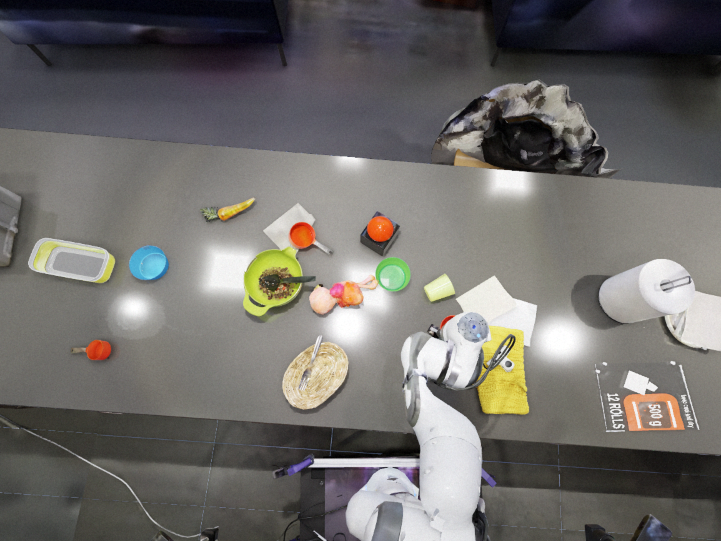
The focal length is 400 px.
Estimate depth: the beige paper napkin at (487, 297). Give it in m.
1.38
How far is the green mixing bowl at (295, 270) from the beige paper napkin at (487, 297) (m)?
0.66
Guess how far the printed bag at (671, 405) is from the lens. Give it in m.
1.27
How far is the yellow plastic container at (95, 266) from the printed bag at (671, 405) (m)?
1.98
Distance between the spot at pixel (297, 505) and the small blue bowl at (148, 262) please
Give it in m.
1.42
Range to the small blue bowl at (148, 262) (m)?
1.41
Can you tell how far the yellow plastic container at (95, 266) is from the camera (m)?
1.40
